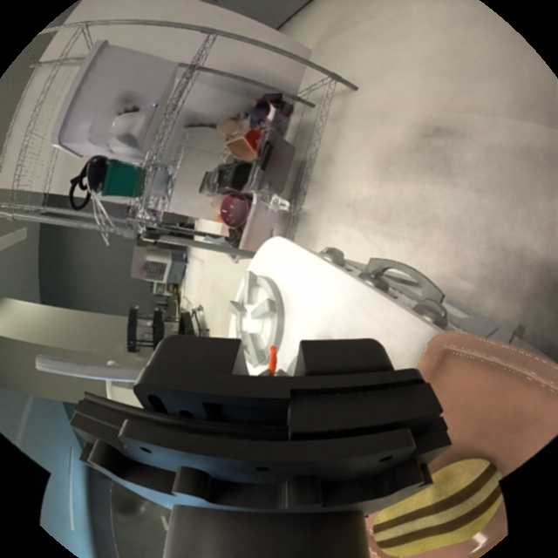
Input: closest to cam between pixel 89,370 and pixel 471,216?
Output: Pixel 89,370
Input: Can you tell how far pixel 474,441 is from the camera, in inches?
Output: 3 inches
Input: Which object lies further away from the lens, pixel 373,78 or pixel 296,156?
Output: Pixel 296,156
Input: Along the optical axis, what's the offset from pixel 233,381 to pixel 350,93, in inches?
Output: 32 inches
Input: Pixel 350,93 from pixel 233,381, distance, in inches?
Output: 49 inches
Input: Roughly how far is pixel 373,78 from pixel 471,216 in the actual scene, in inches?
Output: 31 inches
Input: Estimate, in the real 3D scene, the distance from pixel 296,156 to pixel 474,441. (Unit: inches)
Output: 53 inches
